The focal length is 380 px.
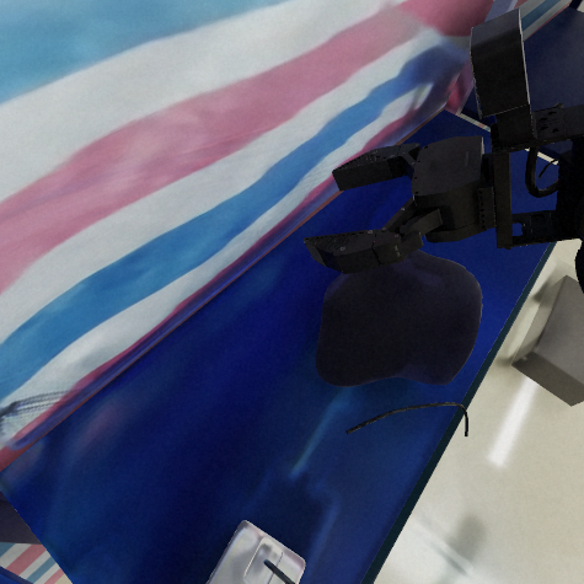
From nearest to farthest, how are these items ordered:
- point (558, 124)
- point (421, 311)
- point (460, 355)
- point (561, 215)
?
point (558, 124)
point (561, 215)
point (460, 355)
point (421, 311)

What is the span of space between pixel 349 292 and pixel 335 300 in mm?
24

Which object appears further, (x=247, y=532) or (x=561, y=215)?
(x=247, y=532)

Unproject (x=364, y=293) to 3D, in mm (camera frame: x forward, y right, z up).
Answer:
(521, 100, -2)

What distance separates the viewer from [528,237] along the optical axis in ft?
1.065

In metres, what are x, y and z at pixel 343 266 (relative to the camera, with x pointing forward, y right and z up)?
(0.343, 0.047, 0.023)

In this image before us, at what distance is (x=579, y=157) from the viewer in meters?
0.269

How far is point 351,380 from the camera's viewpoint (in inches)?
18.72

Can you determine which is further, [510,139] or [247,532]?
[247,532]

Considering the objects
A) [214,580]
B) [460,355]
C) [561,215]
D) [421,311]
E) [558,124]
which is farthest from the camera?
[421,311]

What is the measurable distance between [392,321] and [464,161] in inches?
9.33

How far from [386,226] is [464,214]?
0.208 ft

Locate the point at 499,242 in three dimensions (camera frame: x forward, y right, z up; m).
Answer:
(0.331, 0.181, 0.043)

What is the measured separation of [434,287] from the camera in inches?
19.62

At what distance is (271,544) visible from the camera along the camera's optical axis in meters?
0.336

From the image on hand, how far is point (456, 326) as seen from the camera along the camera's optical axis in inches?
19.23

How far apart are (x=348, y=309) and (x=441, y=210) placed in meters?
0.220

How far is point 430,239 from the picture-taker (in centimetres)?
34.5

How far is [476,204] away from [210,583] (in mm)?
414

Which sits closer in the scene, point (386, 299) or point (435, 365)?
point (435, 365)

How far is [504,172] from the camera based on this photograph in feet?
0.926

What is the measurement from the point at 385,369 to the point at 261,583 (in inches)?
10.55

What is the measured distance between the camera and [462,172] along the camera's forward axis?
0.308 metres
